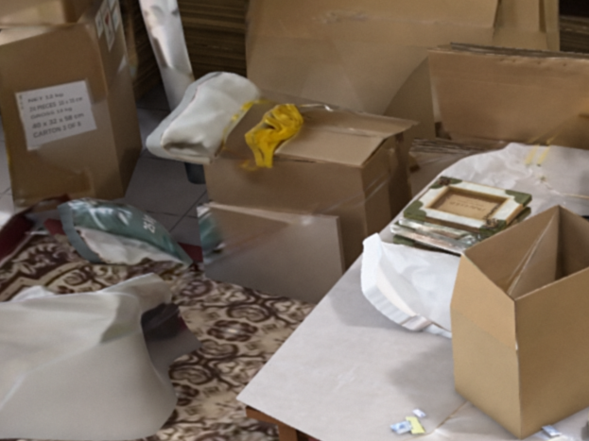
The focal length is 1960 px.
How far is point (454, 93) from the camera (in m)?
4.83
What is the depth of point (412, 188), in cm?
504.8
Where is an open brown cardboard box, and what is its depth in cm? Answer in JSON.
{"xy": [525, 312], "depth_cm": 363.9}
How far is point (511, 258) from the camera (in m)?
3.87
